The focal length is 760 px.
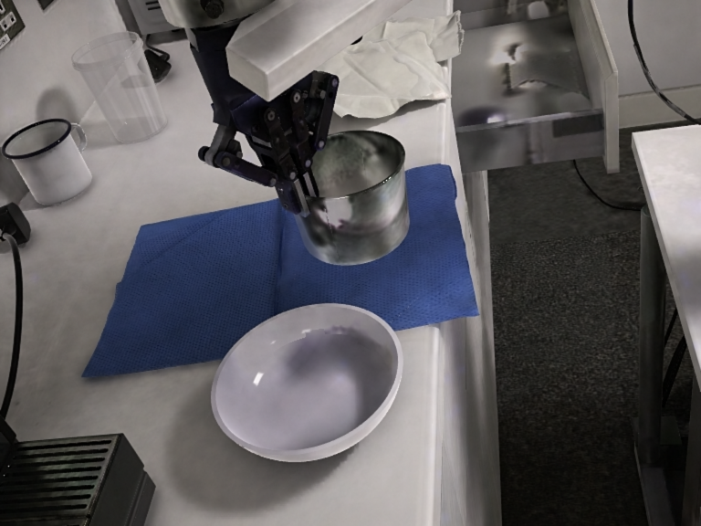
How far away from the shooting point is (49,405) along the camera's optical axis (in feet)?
2.341

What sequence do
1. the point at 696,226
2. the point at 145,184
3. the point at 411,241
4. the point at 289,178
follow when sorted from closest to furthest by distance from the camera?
the point at 289,178
the point at 411,241
the point at 696,226
the point at 145,184

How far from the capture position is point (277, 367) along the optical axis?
0.659m

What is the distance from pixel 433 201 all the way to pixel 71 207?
485mm

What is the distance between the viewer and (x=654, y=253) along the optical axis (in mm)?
1105

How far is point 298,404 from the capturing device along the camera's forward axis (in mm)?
629

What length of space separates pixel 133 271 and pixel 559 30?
1.042 metres

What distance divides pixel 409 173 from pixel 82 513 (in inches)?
20.10

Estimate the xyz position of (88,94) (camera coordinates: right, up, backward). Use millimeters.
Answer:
(-423, 273, -1231)

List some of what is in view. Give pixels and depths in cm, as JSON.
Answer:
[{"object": "white mug", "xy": [68, 176], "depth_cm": 99.2}, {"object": "crumpled white towels", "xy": [389, 89], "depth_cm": 101.5}, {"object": "clear plastic container", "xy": [122, 72], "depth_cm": 102.8}]

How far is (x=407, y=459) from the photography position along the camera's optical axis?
22.80 inches

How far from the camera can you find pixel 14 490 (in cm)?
55.0

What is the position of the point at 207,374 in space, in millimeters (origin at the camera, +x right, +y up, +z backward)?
(-131, -103, -698)

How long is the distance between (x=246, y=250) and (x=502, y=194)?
1597 millimetres

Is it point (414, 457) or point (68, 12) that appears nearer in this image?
point (414, 457)

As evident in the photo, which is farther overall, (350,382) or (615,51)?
(615,51)

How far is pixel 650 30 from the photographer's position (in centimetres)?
223.0

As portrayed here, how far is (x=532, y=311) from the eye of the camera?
75.14 inches
